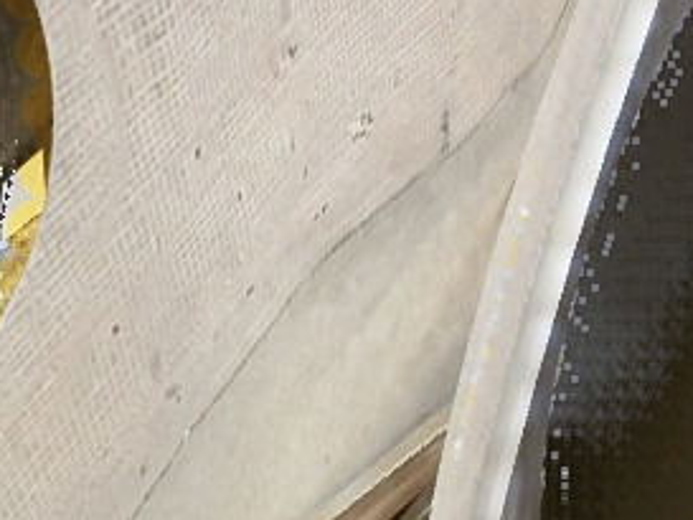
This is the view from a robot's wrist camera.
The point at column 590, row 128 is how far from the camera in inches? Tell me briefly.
Maybe 3.3 inches.
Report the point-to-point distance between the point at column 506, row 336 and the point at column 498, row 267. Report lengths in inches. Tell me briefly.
About 0.4 inches apart.
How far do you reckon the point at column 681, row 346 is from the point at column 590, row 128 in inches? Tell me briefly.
Somewhere around 4.1 inches.
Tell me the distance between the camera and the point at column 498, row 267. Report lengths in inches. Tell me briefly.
The depth is 3.8 inches.
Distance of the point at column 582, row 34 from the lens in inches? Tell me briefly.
3.7 inches from the camera.
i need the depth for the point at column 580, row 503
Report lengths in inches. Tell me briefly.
I'd estimate 6.5 inches.
